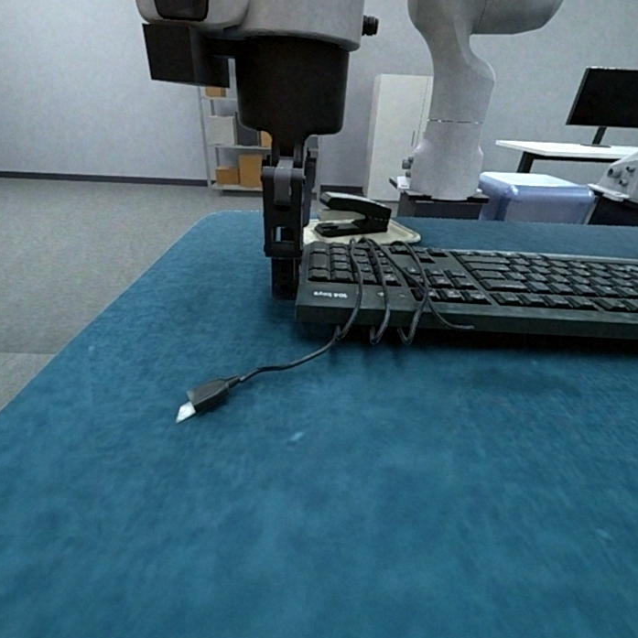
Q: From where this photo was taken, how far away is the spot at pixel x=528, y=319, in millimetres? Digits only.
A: 245
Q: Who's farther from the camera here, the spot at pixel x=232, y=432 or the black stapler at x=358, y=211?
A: black stapler at x=358, y=211
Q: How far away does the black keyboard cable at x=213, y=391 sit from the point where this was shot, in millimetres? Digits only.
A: 202
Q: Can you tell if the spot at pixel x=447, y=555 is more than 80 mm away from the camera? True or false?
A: True.
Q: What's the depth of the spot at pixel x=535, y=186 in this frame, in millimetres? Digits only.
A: 747
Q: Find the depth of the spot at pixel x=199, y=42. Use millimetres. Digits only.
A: 195
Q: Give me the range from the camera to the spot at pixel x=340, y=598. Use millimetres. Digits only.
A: 131
